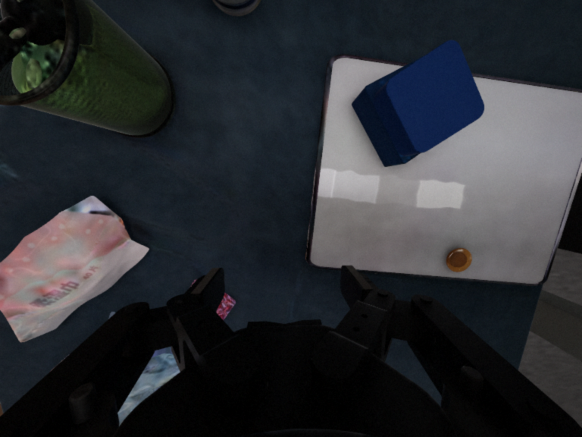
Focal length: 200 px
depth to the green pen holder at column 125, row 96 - 152 millimetres
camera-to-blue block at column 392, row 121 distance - 162 millimetres
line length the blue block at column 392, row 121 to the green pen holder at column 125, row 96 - 212 millimetres
